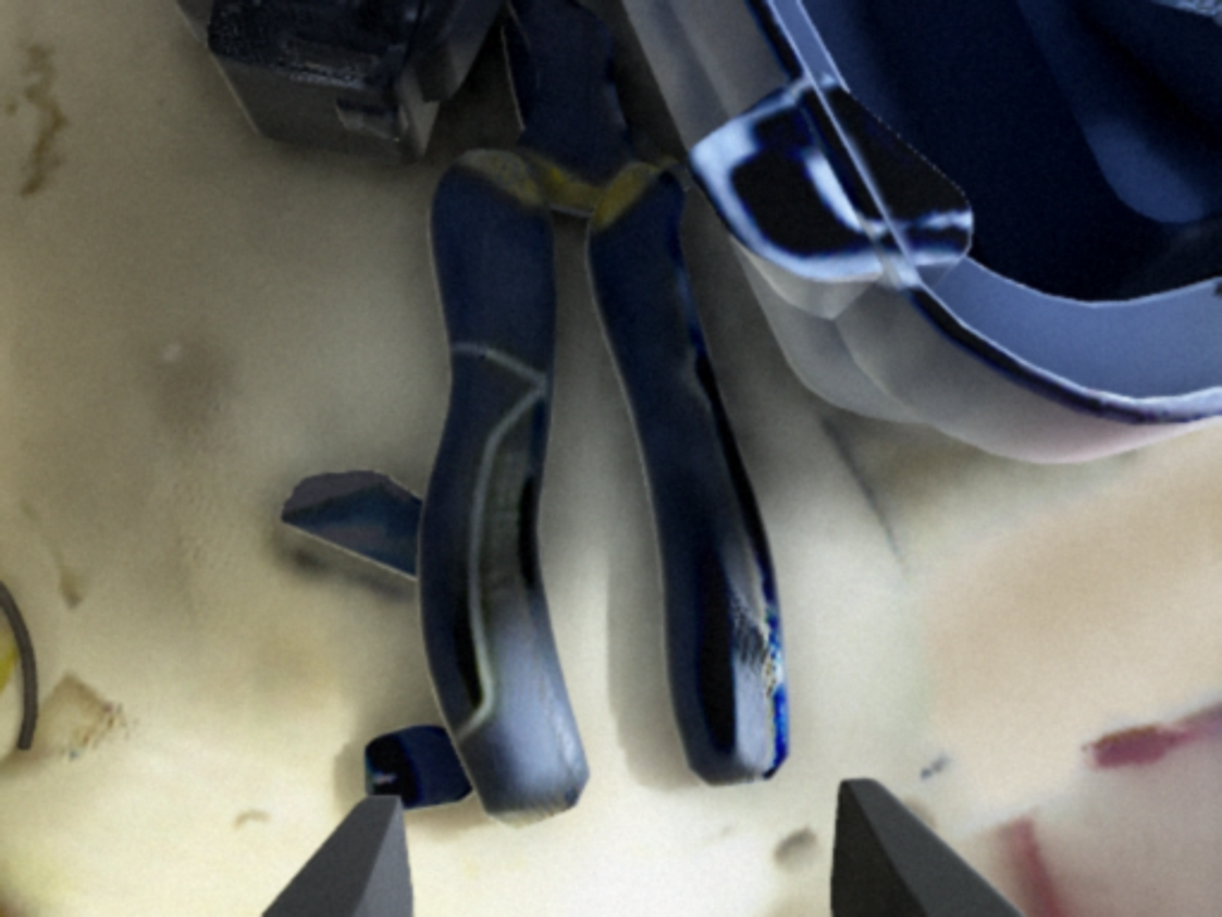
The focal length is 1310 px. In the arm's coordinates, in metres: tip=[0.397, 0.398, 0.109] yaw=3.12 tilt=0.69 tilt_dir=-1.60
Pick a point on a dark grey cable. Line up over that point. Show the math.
Dark grey cable: pixel (22, 631)
Going straight down, the gripper lands at: (606, 776)
Gap right in the image ≈ -0.107 m
Gap up in the image ≈ 0.031 m
Image right, in the arm's axes = (cos(yaw), sin(yaw)) = (cos(3.12), sin(3.12)) = (-1.000, 0.022)
Image up, in the arm's axes = (-sin(yaw), cos(yaw)) = (-0.022, -1.000)
Move = gap right × image right + gap up × image up = -0.107 × (-1.000, 0.022) + 0.031 × (-0.022, -1.000) = (0.106, -0.033) m
Goal = tip + move = (0.397, 0.398) + (0.106, -0.033) = (0.503, 0.365) m
Length of the move = √(0.106² + (-0.033)²) = 0.111 m
Lined up to begin with (within 0.02 m)? 0.111 ≥ 0.02, so no
